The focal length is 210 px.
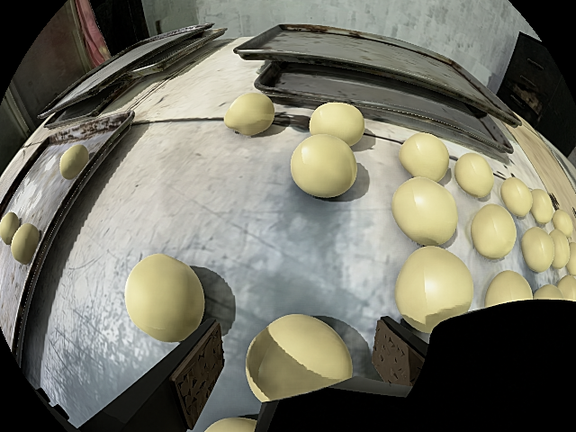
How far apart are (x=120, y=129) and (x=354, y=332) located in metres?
0.35

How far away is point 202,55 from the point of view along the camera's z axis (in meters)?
0.48

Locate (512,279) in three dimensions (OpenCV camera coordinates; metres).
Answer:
(0.184, 0.052, 0.098)

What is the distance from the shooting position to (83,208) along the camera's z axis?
0.18m

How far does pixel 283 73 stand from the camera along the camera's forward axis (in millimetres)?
329

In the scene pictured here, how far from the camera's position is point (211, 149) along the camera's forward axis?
0.22 meters

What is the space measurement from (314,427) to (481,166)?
269 millimetres

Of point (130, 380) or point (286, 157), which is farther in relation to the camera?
point (286, 157)

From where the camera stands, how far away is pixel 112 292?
0.424 feet

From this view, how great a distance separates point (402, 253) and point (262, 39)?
55.7 cm

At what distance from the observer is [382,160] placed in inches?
8.17

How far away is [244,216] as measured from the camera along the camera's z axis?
0.17 meters

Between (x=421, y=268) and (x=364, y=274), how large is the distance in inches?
1.70

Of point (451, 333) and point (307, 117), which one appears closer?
point (451, 333)

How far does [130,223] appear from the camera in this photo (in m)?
0.17

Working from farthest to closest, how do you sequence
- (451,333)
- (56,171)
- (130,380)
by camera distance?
1. (56,171)
2. (130,380)
3. (451,333)

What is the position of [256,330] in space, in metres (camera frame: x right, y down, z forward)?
(-0.021, 0.074, 0.122)

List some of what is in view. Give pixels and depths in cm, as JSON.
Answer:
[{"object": "raw dough ball", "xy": [149, 305], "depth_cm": 9.2}]
